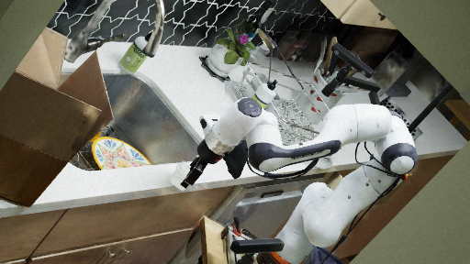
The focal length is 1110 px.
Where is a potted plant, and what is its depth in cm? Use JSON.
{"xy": [220, 57], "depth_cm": 404.4}
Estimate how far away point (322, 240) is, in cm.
323.9
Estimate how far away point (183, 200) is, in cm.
346.0
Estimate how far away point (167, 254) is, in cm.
373.3
